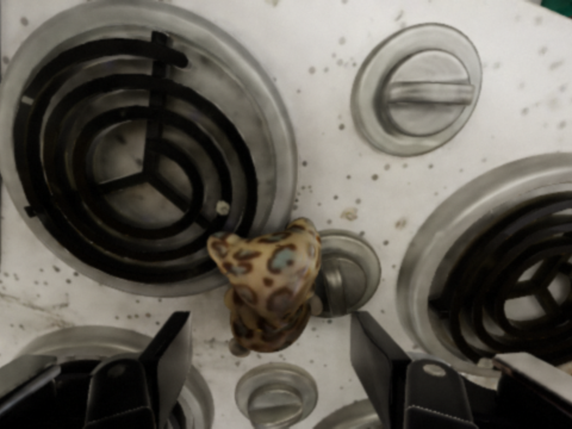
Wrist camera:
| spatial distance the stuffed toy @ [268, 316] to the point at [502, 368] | 7.4 cm |
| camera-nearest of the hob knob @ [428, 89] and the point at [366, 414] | the hob knob @ [428, 89] |
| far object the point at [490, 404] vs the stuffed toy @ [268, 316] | the stuffed toy @ [268, 316] |
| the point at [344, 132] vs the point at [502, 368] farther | the point at [344, 132] |
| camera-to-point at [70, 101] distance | 10.3 cm |
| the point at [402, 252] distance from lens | 16.1 cm |
